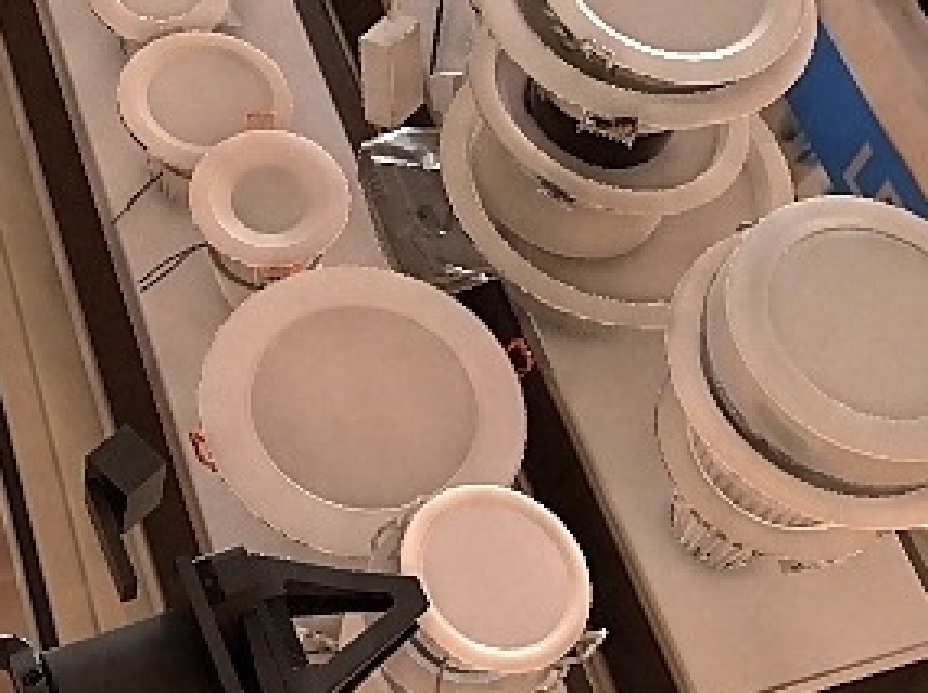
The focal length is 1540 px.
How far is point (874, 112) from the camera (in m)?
1.056
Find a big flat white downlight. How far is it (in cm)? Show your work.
Location: (343, 353)
Edges: (205, 360), (520, 465)
Apparent size = √((520 − 205)² + (465 − 360)²) = 332 px
True size ≈ 17.3 cm
Depth = focal length × true size / apparent size = 1540 × 17.3 / 332 = 80.2 cm
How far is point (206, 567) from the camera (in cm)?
58.1
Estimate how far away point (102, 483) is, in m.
0.625
